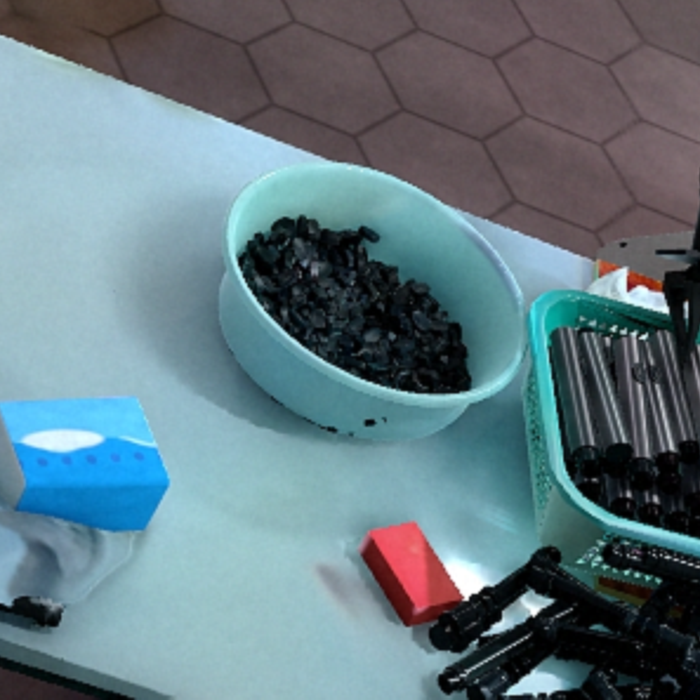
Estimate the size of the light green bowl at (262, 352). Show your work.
Real span ≈ 29.7 cm
Opposite edges: (221, 232), (513, 378)
Span in pixels = √((513 - 221)² + (378 - 232)²) = 326 px
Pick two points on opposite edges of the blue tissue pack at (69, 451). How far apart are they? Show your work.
Real span ≈ 10.5 cm
Opposite edges: (67, 398), (73, 523)
Span in pixels = √((73 - 67)² + (523 - 398)²) = 125 px
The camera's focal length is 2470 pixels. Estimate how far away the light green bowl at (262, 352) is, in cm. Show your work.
Distance = focal length × real span / span in pixels = 2470 × 29.7 / 326 = 225.0 cm
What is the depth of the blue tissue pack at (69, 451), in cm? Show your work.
Distance = focal length × real span / span in pixels = 2470 × 10.5 / 125 = 207.5 cm
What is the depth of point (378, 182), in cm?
239.6
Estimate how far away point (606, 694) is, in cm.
206.4
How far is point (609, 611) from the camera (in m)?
2.127
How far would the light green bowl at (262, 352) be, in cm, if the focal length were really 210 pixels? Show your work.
Distance = focal length × real span / span in pixels = 210 × 29.7 / 326 = 19.1 cm
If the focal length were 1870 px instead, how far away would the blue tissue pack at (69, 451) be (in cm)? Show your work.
Distance = focal length × real span / span in pixels = 1870 × 10.5 / 125 = 157.1 cm
